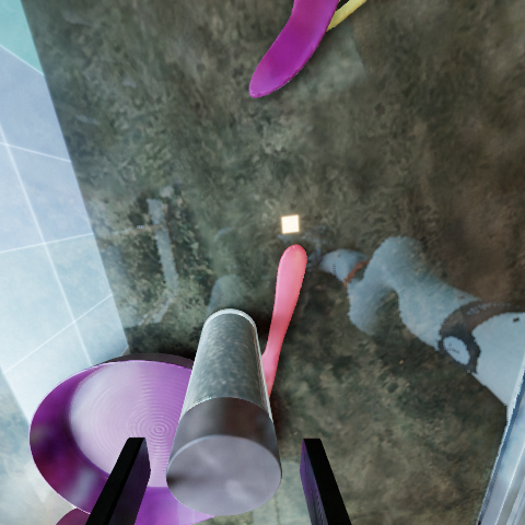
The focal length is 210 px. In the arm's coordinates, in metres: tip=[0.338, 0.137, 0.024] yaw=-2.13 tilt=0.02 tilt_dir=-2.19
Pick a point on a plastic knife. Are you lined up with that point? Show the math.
Plastic knife: at (270, 358)
Where the gripper would land: (230, 339)
Error right in the picture ≈ 0.031 m
Error up in the picture ≈ -0.018 m
Picture right, in the arm's axes = (cos(yaw), sin(yaw)) = (cos(-2.13), sin(-2.13)) = (-0.531, -0.848)
Picture up, in the arm's axes = (-sin(yaw), cos(yaw)) = (0.848, -0.531)
Move = error right × picture right + error up × picture up = 0.031 × (-0.531, -0.848) + (-0.018) × (0.848, -0.531) = (-0.032, -0.017) m
Goal = tip + move = (0.338, 0.137) + (-0.032, -0.017) = (0.306, 0.120) m
Distance to move = √((-0.032)² + (-0.017)²) = 0.036 m
Lined up (within 0.02 m)? 0.036 ≥ 0.02, so no
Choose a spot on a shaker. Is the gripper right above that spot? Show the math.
Shaker: at (231, 356)
Where the gripper would land: (230, 339)
Error right in the picture ≈ 0.001 m
Error up in the picture ≈ 0.024 m (measured in the arm's xy plane; from this camera angle, the point appears below the landing spot)
Picture right, in the arm's axes = (cos(yaw), sin(yaw)) = (cos(-2.13), sin(-2.13)) = (-0.531, -0.848)
Picture up, in the arm's axes = (-sin(yaw), cos(yaw)) = (0.848, -0.531)
Move = error right × picture right + error up × picture up = 0.001 × (-0.531, -0.848) + 0.024 × (0.848, -0.531) = (0.020, -0.014) m
Goal = tip + move = (0.338, 0.137) + (0.020, -0.014) = (0.358, 0.123) m
Distance to move = √(0.020² + (-0.014)²) = 0.024 m
Lined up (within 0.02 m)? 0.024 ≥ 0.02, so no
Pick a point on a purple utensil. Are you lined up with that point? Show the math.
Purple utensil: at (283, 69)
Where the gripper would land: (230, 339)
Error right in the picture ≈ 0.030 m
Error up in the picture ≈ 0.171 m
Picture right, in the arm's axes = (cos(yaw), sin(yaw)) = (cos(-2.13), sin(-2.13)) = (-0.531, -0.848)
Picture up, in the arm's axes = (-sin(yaw), cos(yaw)) = (0.848, -0.531)
Move = error right × picture right + error up × picture up = 0.030 × (-0.531, -0.848) + 0.171 × (0.848, -0.531) = (0.129, -0.116) m
Goal = tip + move = (0.338, 0.137) + (0.129, -0.116) = (0.467, 0.021) m
Distance to move = √(0.129² + (-0.116)²) = 0.173 m
Lined up (within 0.02 m)? 0.173 ≥ 0.02, so no
